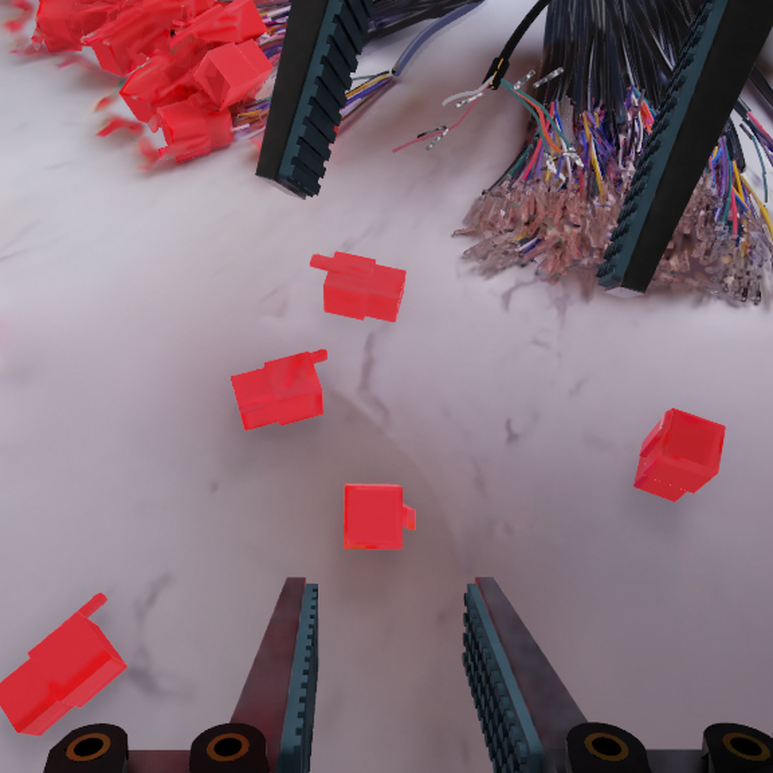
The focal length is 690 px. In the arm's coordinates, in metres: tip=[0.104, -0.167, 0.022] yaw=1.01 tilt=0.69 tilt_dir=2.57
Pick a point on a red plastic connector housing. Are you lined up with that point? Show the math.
Red plastic connector housing: at (364, 298)
Going straight down, the gripper lands at: (381, 656)
Gap right in the picture ≈ -0.005 m
Gap up in the picture ≈ 0.123 m
Picture right, in the arm's axes = (cos(yaw), sin(yaw)) = (cos(1.01), sin(1.01)) = (0.532, 0.847)
Picture up, in the arm's axes = (-sin(yaw), cos(yaw)) = (-0.847, 0.532)
Move = gap right × picture right + gap up × picture up = -0.005 × (0.532, 0.847) + 0.123 × (-0.847, 0.532) = (-0.107, 0.061) m
New position = tip + move = (0.104, -0.167) + (-0.107, 0.061) = (-0.003, -0.106) m
Distance to move = √((-0.107)² + 0.061²) = 0.123 m
Lined up (within 0.02 m)? 0.123 ≥ 0.02, so no
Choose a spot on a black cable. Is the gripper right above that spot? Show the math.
Black cable: at (502, 66)
Going straight down, the gripper lands at: (381, 656)
Gap right in the picture ≈ 0.058 m
Gap up in the picture ≈ 0.249 m
Picture right, in the arm's axes = (cos(yaw), sin(yaw)) = (cos(1.01), sin(1.01)) = (0.532, 0.847)
Picture up, in the arm's axes = (-sin(yaw), cos(yaw)) = (-0.847, 0.532)
Move = gap right × picture right + gap up × picture up = 0.058 × (0.532, 0.847) + 0.249 × (-0.847, 0.532) = (-0.180, 0.182) m
New position = tip + move = (0.104, -0.167) + (-0.180, 0.182) = (-0.076, 0.015) m
Distance to move = √((-0.180)² + 0.182²) = 0.256 m
Lined up (within 0.02 m)? 0.256 ≥ 0.02, so no
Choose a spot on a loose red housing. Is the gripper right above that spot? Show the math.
Loose red housing: at (82, 660)
Going straight down, the gripper lands at: (381, 656)
Gap right in the picture ≈ -0.082 m
Gap up in the picture ≈ -0.004 m
Picture right, in the arm's axes = (cos(yaw), sin(yaw)) = (cos(1.01), sin(1.01)) = (0.532, 0.847)
Picture up, in the arm's axes = (-sin(yaw), cos(yaw)) = (-0.847, 0.532)
Move = gap right × picture right + gap up × picture up = -0.082 × (0.532, 0.847) + (-0.004) × (-0.847, 0.532) = (-0.040, -0.072) m
New position = tip + move = (0.104, -0.167) + (-0.040, -0.072) = (0.064, -0.239) m
Distance to move = √((-0.040)² + (-0.072)²) = 0.082 m
Lined up (within 0.02 m)? 0.082 ≥ 0.02, so no
